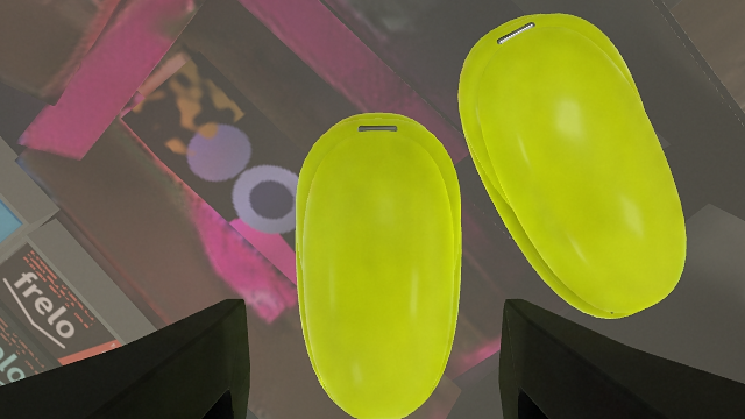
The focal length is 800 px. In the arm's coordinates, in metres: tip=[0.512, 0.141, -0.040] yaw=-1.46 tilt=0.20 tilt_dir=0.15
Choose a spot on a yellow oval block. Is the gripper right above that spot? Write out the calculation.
Yellow oval block: pixel (364, 275)
Where the gripper would land: (375, 305)
Error right in the picture: about -0.001 m
Error up in the picture: about 0.005 m
Picture right, in the arm's axes = (cos(yaw), sin(yaw)) = (cos(-1.46), sin(-1.46)) = (0.111, -0.994)
Picture up, in the arm's axes = (-sin(yaw), cos(yaw)) = (0.994, 0.111)
Move = error right * picture right + error up * picture up = -0.001 * (0.111, -0.994) + 0.005 * (0.994, 0.111) = (0.005, 0.002) m
New position = tip + move = (0.512, 0.141) + (0.005, 0.002) = (0.517, 0.143) m
Length of the move = sqrt(0.005^2 + 0.002^2) = 0.005 m
Lined up (within 0.02 m)? 0.005 < 0.02, so yes
